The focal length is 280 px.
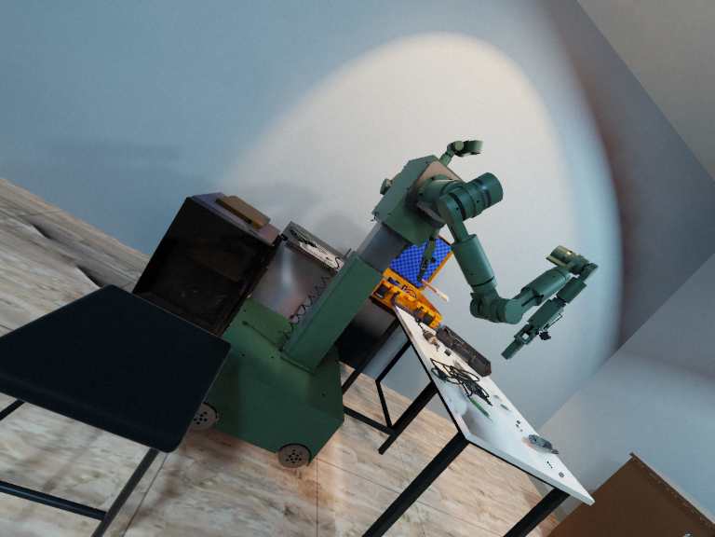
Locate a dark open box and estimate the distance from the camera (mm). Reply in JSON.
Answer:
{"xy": [481, 365], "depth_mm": 1231}

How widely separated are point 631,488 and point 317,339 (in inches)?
83.04

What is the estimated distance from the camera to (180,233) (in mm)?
1294

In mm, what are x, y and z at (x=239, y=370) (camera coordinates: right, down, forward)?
(-419, 362, 1008)

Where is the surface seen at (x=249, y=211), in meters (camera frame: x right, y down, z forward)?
(-0.603, -0.321, 1.591)

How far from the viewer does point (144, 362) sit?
65.8cm

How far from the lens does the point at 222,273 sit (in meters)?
1.367

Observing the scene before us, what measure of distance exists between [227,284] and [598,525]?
8.456ft

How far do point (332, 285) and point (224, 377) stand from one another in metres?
0.523

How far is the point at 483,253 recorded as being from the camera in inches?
30.35

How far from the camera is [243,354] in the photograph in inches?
42.90

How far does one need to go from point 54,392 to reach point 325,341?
0.833 metres

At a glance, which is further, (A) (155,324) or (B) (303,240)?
(B) (303,240)

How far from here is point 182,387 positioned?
0.663 meters

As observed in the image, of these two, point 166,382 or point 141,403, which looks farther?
point 166,382

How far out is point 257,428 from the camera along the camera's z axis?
1081 mm

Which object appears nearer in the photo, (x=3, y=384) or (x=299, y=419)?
(x=3, y=384)

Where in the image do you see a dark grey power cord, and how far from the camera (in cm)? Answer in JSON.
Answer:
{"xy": [442, 375], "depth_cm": 86.6}

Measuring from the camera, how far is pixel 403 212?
3.371 feet

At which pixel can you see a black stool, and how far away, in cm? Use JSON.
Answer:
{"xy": [128, 364], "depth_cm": 63.0}
